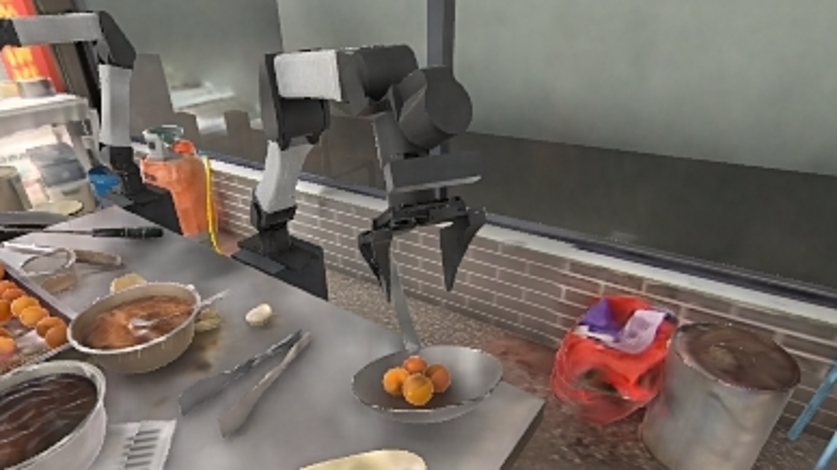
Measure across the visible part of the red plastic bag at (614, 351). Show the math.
True size ≈ 45.4 cm
Opposite edges: (591, 422), (633, 295)
Apparent size = sqrt((633 - 591)^2 + (422 - 295)^2) = 134 px
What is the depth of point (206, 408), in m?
0.660
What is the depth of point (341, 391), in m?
0.679
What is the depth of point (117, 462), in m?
0.586
